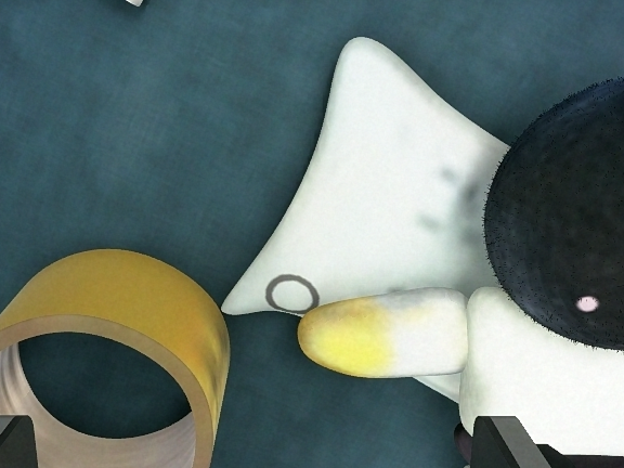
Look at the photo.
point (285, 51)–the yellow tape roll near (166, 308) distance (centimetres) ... 10
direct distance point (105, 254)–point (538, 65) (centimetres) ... 17
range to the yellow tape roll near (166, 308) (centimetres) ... 21
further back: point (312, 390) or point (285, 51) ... point (312, 390)
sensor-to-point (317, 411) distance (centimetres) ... 26
